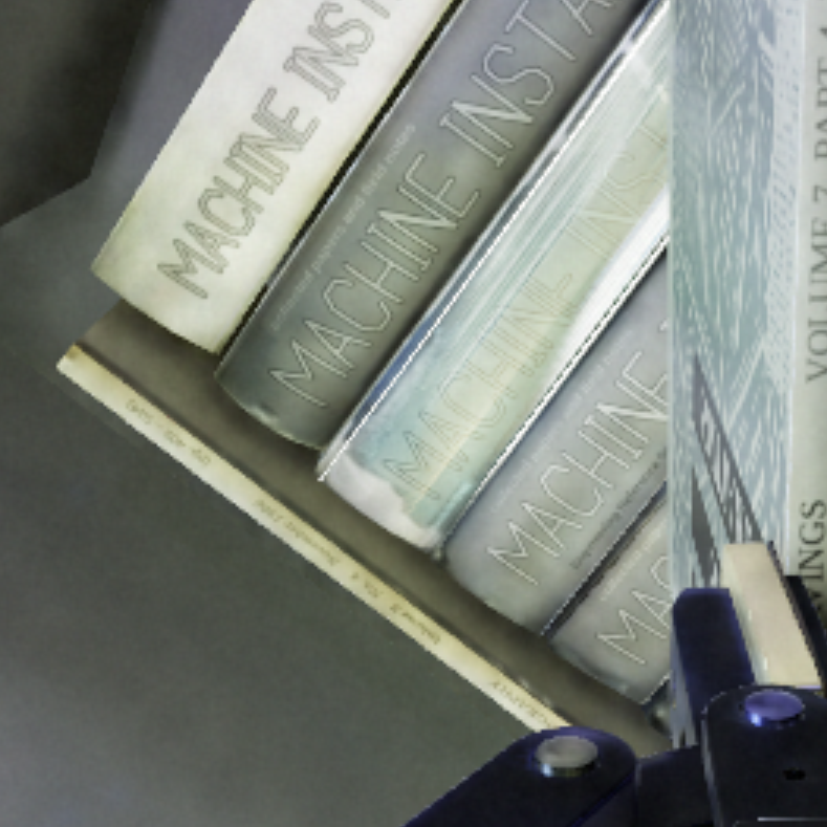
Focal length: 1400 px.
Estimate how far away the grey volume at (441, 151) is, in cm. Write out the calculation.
Actual size ≈ 3.9 cm
Edges: (387, 113), (509, 200)
Apparent size = √((509 - 387)² + (200 - 113)²) = 150 px
Distance from the camera = focal length · actual size / apparent size = 1400 · 3.9 / 150 = 36.4 cm
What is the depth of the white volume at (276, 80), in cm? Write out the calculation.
Actual size ≈ 4.1 cm
Edges: (226, 47), (361, 136)
Apparent size = √((361 - 226)² + (136 - 47)²) = 162 px
Distance from the camera = focal length · actual size / apparent size = 1400 · 4.1 / 162 = 35.4 cm
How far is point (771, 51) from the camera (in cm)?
15.0
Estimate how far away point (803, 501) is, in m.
0.147
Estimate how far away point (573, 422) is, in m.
0.403
